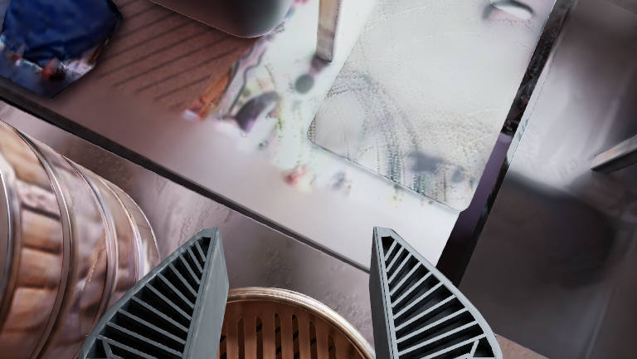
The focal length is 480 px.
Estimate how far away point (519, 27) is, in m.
0.682
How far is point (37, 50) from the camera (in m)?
0.638
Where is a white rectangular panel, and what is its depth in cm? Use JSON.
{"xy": [407, 91], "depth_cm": 65.5}
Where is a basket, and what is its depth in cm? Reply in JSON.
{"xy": [342, 331], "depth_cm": 33.0}
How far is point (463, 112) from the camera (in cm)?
65.0
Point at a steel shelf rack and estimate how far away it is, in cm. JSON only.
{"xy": [333, 19], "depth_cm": 56.6}
